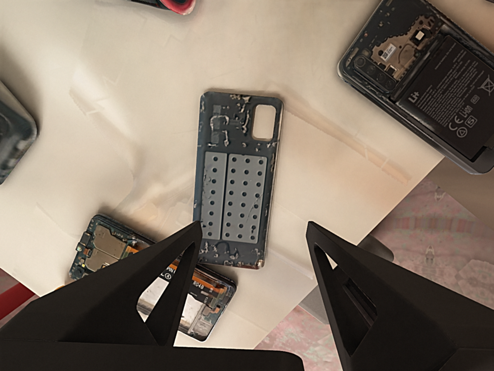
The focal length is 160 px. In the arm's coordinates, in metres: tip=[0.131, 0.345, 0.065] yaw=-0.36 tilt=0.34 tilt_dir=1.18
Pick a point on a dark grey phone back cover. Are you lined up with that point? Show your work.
Dark grey phone back cover: pixel (235, 232)
Spot straight below the gripper: (253, 213)
Offset right in the picture ≈ -0.017 m
Offset up in the picture ≈ -0.019 m
Picture right, in the arm's axes = (cos(yaw), sin(yaw)) = (cos(-0.36), sin(-0.36)) = (0.936, -0.352)
Picture up, in the arm's axes = (-sin(yaw), cos(yaw)) = (0.352, 0.936)
Move = offset right × picture right + offset up × picture up = -0.017 × (0.936, -0.352) + (-0.019) × (0.352, 0.936) = (-0.023, -0.012) m
Target = tip + move = (0.131, 0.345) + (-0.023, -0.012) = (0.108, 0.333) m
Length of the move = √((-0.023)² + (-0.012)²) = 0.026 m
Lined up (within 0.02 m)? 0.026 ≥ 0.02, so no
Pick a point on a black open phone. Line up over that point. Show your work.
Black open phone: pixel (388, 58)
Spot straight below the gripper: (253, 213)
Offset right in the picture ≈ 0.106 m
Offset up in the picture ≈ 0.127 m
Picture right, in the arm's axes = (cos(yaw), sin(yaw)) = (cos(-0.36), sin(-0.36)) = (0.936, -0.352)
Picture up, in the arm's axes = (-sin(yaw), cos(yaw)) = (0.352, 0.936)
Move = offset right × picture right + offset up × picture up = 0.106 × (0.936, -0.352) + 0.127 × (0.352, 0.936) = (0.144, 0.082) m
Target = tip + move = (0.131, 0.345) + (0.144, 0.082) = (0.275, 0.427) m
Length of the move = √(0.144² + 0.082²) = 0.166 m
Lined up before moving (within 0.02 m)? 0.166 ≥ 0.02, so no
